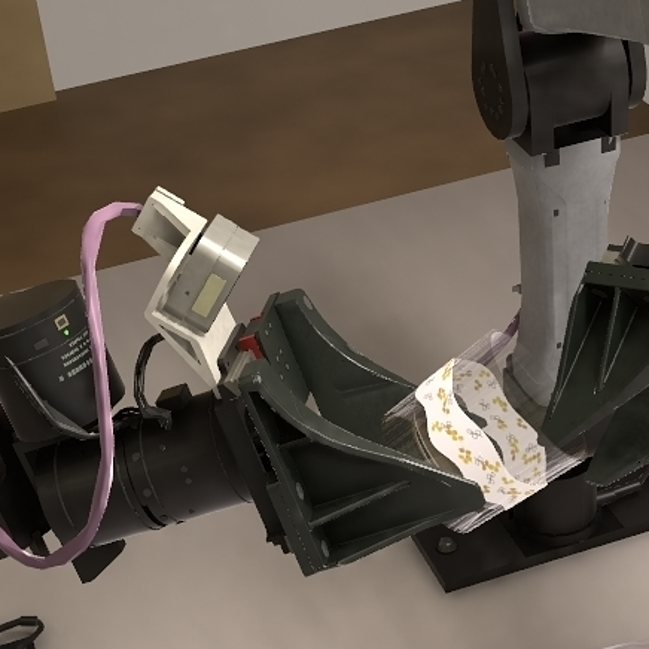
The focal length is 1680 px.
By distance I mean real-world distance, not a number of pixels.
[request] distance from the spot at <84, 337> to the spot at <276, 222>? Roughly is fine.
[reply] About 1.9 m.
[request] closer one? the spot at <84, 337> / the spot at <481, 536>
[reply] The spot at <84, 337>.
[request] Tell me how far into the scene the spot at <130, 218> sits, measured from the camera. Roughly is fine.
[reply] About 2.7 m.
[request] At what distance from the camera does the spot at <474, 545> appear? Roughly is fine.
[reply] About 1.2 m.
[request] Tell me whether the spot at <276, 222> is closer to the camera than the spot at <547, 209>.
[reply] No.
